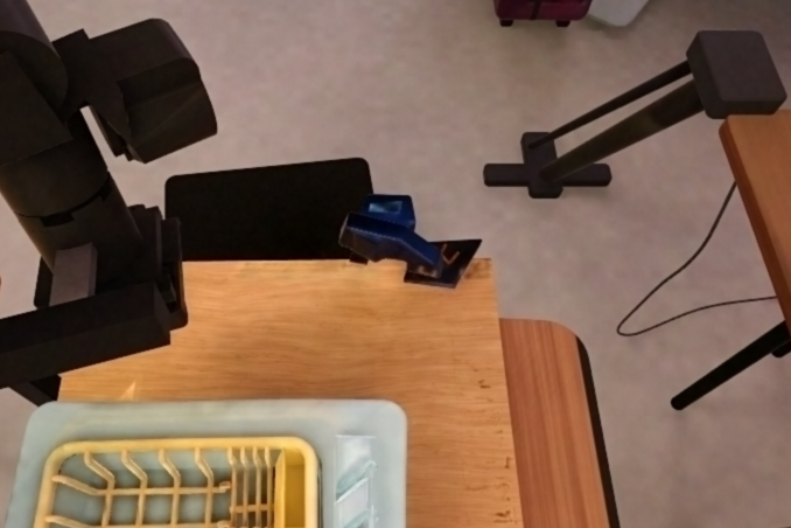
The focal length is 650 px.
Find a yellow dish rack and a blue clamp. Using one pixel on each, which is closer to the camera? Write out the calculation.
Yellow dish rack: pixel (301, 488), depth ≈ 48.1 cm
Blue clamp: pixel (392, 233), depth ≈ 55.9 cm
Depths: 48.1 < 55.9
Closer: yellow dish rack
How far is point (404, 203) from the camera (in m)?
0.578
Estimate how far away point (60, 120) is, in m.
0.304
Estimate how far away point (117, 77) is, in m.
0.330
